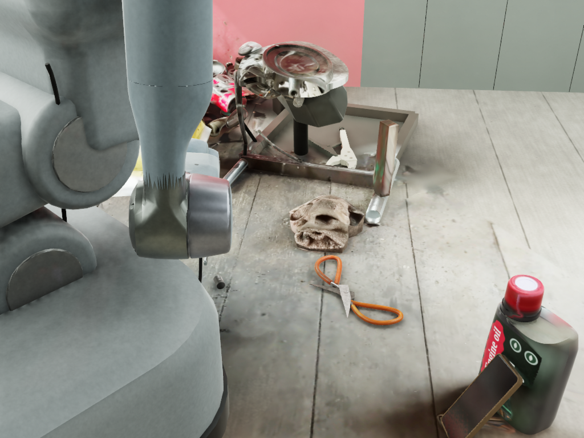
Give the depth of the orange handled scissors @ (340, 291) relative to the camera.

124.3 centimeters.

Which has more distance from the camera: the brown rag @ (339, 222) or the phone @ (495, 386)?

The brown rag.

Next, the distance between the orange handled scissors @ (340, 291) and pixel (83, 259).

55.5 centimeters.

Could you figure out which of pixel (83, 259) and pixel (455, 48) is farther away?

Pixel (455, 48).

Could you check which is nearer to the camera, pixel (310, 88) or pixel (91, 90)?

Pixel (91, 90).

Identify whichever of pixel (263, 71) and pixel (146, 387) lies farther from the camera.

Pixel (263, 71).

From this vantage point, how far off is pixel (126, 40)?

63.9 centimeters.

